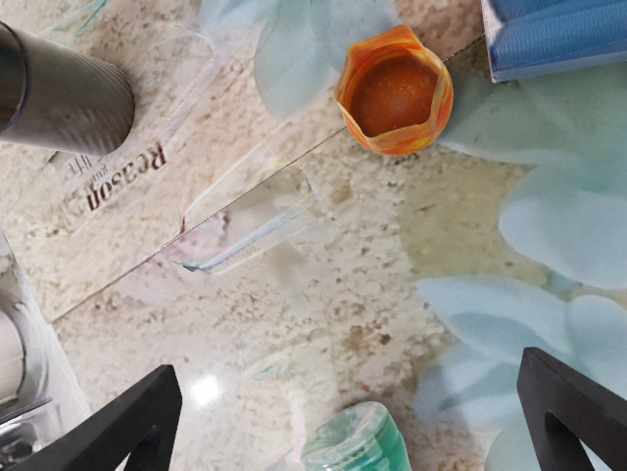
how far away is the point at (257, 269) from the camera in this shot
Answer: 13.0 inches
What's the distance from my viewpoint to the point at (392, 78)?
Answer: 11.4 inches
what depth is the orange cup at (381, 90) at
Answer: 11.5 inches
